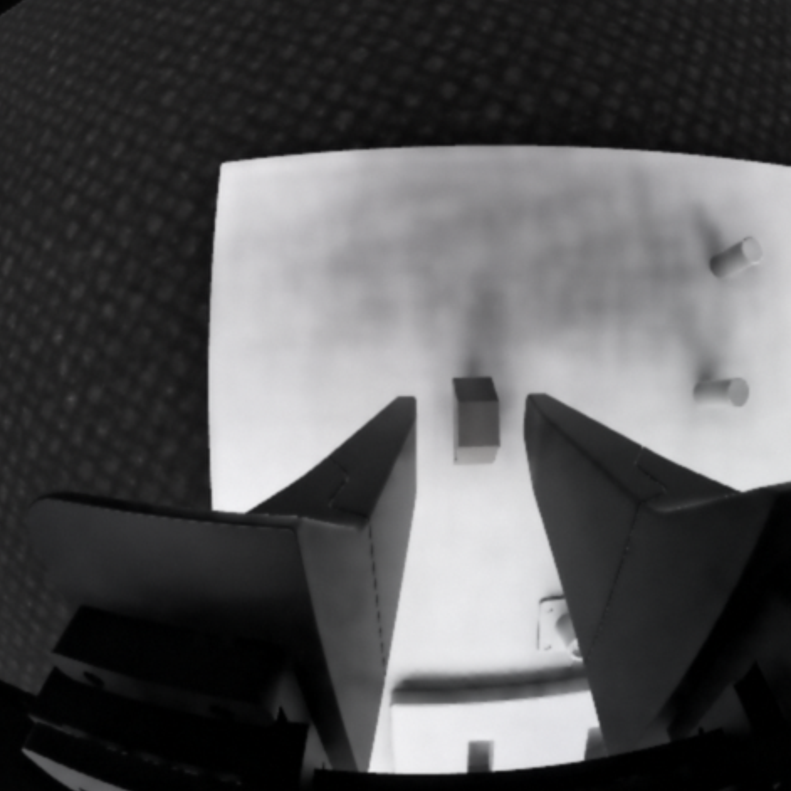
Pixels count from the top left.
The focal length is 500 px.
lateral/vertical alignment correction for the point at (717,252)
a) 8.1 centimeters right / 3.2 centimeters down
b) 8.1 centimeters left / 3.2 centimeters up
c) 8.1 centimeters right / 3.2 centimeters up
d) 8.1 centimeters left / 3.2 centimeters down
c)
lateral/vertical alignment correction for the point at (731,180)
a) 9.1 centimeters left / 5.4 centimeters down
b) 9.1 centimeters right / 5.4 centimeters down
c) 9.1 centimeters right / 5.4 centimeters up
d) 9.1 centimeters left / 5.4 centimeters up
c)
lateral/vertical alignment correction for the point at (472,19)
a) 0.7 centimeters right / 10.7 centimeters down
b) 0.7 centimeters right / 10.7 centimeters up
b)
